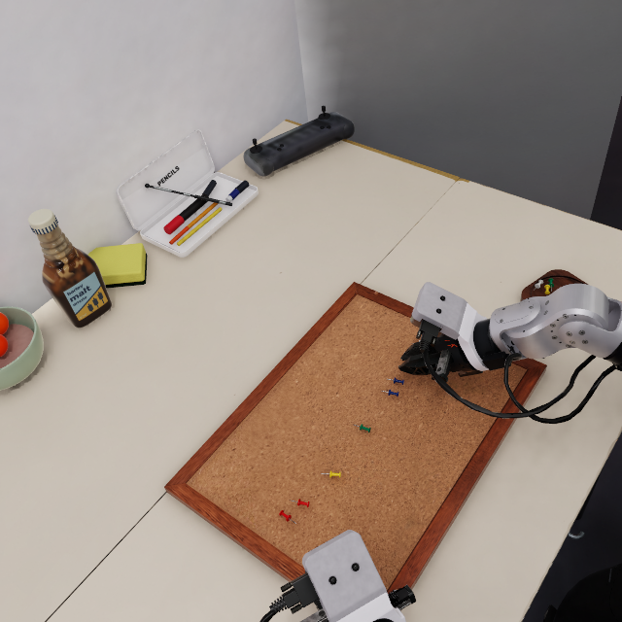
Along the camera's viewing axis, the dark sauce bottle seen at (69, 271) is 0.91 m out.
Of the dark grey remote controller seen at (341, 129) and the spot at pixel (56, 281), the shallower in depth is the spot at pixel (56, 281).
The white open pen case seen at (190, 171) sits 1.17 m from the camera.
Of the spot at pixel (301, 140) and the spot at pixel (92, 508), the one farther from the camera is the spot at pixel (301, 140).
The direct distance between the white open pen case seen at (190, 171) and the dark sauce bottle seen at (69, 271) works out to 0.34 m.
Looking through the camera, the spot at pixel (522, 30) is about 1.28 m away.
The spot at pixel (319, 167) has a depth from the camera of 1.20 m.
